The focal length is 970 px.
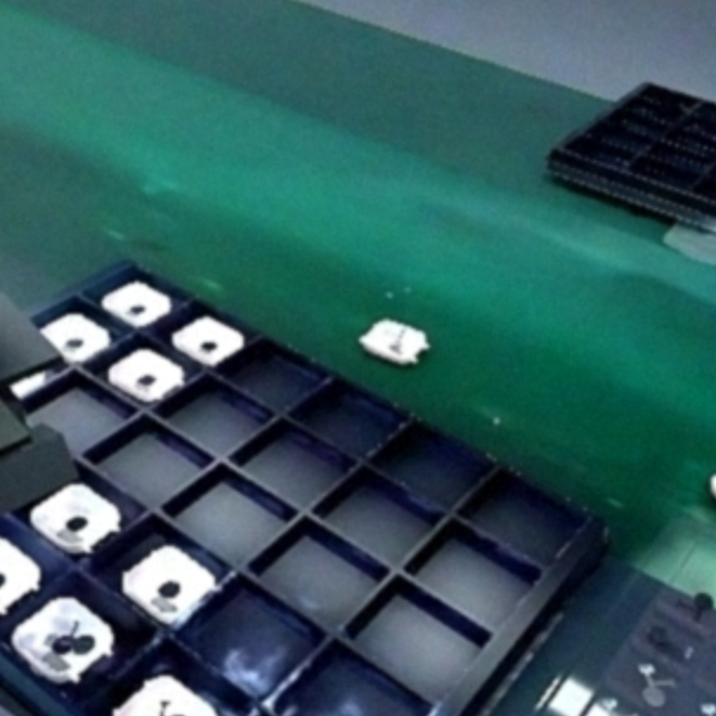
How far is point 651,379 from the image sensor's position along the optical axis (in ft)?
2.607

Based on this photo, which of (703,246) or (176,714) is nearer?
(176,714)

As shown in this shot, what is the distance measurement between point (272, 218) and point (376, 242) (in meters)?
0.108

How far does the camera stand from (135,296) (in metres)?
0.833

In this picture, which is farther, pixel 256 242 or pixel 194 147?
pixel 194 147

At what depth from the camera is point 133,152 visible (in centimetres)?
106.9

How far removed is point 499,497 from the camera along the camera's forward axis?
0.664 meters

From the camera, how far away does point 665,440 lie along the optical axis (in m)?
0.737

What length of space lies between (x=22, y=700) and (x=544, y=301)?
0.530 m

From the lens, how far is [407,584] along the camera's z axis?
0.594m

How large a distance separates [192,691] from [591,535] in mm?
257

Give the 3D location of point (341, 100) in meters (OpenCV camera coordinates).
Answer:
(-0.018, -0.315, 1.189)

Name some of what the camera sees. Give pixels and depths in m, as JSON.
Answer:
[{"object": "white housing", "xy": [168, 568], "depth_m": 0.616}]

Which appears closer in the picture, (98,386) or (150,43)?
(98,386)

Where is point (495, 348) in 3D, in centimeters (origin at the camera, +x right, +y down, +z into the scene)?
(11.8, -0.8, 82.2)

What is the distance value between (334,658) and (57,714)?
145mm

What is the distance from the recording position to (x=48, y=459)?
0.444m

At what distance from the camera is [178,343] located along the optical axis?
0.774 meters
